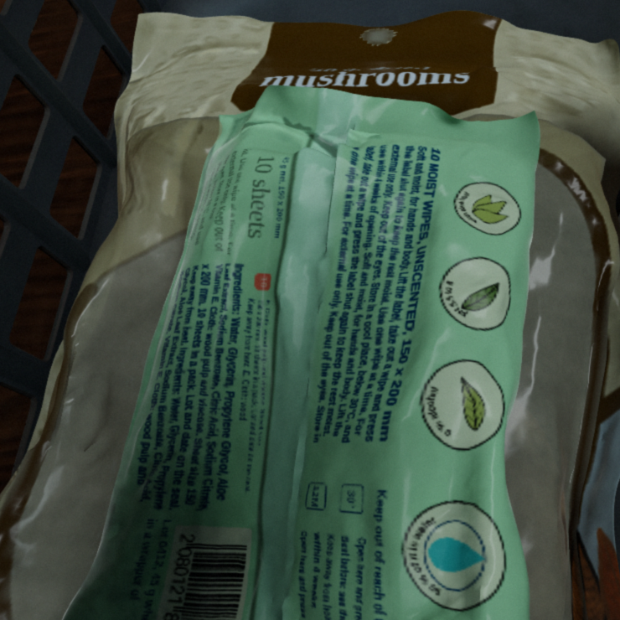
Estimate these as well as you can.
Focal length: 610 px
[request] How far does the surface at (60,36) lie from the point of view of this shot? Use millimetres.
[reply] 291
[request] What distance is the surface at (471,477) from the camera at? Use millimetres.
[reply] 91
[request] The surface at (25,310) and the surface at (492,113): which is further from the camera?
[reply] surface at (25,310)
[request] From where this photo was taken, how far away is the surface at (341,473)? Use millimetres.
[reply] 99
